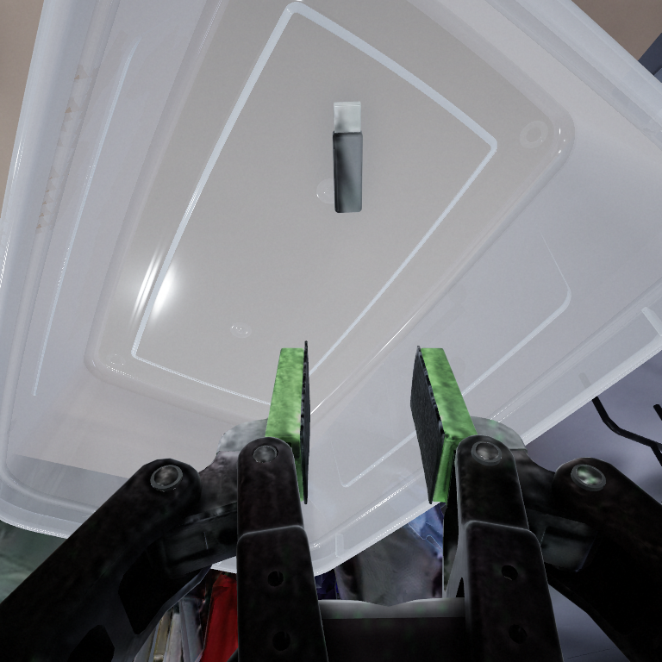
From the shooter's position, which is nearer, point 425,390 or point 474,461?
point 474,461

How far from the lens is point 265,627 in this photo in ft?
0.216

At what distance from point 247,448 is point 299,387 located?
2.5 centimetres

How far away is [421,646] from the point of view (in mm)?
69

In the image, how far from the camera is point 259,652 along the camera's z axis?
0.207ft

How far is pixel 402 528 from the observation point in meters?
0.975

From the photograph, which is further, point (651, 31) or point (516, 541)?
point (651, 31)

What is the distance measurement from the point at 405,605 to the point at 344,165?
193mm

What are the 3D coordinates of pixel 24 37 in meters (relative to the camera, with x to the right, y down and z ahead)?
(-0.128, -0.122, 0.198)

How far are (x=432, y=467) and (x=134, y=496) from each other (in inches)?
2.64

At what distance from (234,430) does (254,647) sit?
5.4 cm

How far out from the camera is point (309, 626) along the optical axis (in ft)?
0.216

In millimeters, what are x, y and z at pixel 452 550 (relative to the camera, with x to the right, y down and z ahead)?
(27, 48, 105)

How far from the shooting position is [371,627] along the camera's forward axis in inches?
2.82

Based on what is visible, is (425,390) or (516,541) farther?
(425,390)

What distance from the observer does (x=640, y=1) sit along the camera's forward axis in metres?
0.192

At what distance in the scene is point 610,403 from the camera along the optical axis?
181.5cm
